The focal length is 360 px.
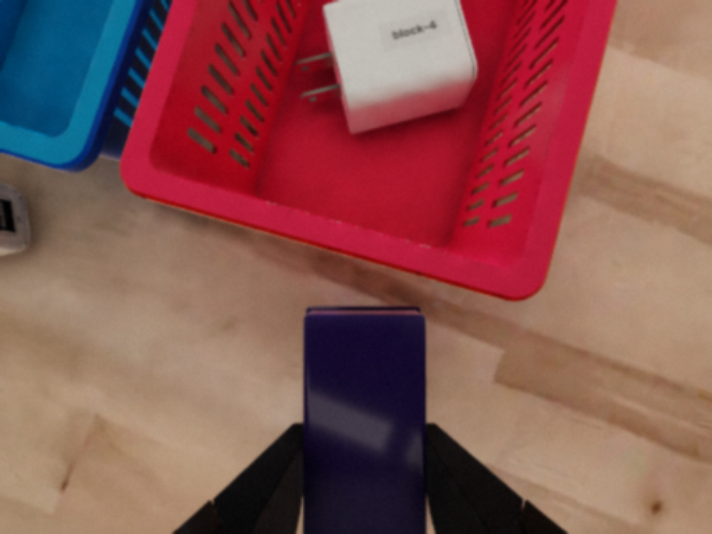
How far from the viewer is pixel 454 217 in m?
0.14

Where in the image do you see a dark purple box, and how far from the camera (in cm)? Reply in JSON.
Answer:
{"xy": [383, 395], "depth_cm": 8.8}

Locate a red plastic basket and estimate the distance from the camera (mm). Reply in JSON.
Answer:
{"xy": [373, 198], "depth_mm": 146}

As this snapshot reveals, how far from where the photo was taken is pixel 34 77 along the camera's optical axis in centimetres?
15.5

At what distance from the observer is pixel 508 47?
0.462ft

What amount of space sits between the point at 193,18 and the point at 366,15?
0.06 metres

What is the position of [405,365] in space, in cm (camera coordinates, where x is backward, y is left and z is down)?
(-8.8, -1.2, 2.4)

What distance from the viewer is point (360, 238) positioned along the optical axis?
8.9 cm

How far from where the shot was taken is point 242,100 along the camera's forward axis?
12.4 centimetres

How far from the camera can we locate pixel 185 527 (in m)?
0.06

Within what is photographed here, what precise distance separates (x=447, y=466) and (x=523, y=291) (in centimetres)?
4.4

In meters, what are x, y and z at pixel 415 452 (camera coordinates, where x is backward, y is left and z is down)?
(-0.087, -0.014, 0.045)

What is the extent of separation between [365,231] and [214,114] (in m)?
0.07

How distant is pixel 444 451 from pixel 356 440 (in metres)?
0.02

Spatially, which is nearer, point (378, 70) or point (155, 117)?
point (155, 117)

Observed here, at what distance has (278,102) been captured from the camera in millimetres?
147

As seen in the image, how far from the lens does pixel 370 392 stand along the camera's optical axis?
0.287 ft

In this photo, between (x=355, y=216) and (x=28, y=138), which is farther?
(x=355, y=216)

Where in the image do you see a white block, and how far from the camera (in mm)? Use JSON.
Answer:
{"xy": [403, 61], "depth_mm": 122}

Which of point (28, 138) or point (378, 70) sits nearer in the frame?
point (28, 138)
